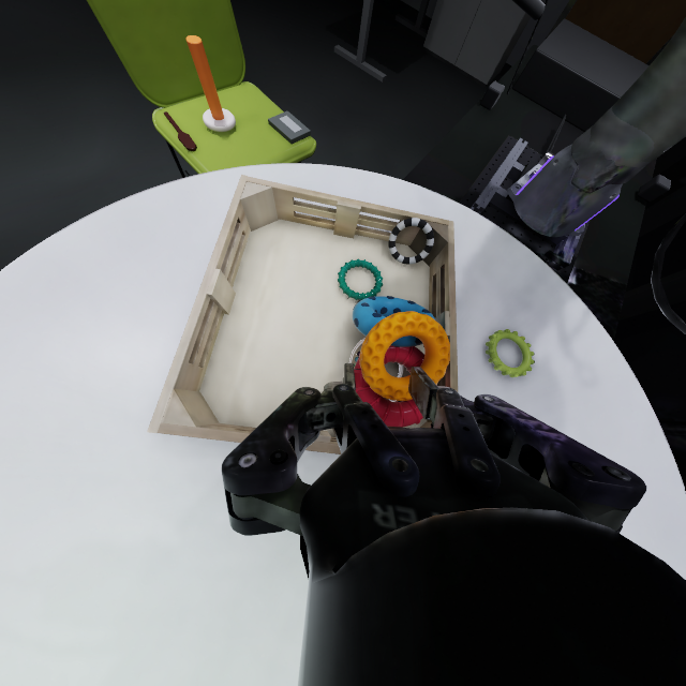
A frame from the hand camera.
line length the orange ring at column 381, row 345 to the dark green ring at column 340, row 274:
0.146 m
the orange ring at column 381, row 345-the dark green ring at column 340, row 274 closer to camera:
The orange ring
the grey box at column 286, row 131 camera distance:
0.806 m
the stacking post at column 222, row 117/the light green ring at column 493, row 340 farther from lens:
The stacking post
sensor-to-point column 407, row 276 distance:
0.325 m
camera depth of point column 46, row 630:
0.182 m
point column 554, row 307 depth value:
0.348 m
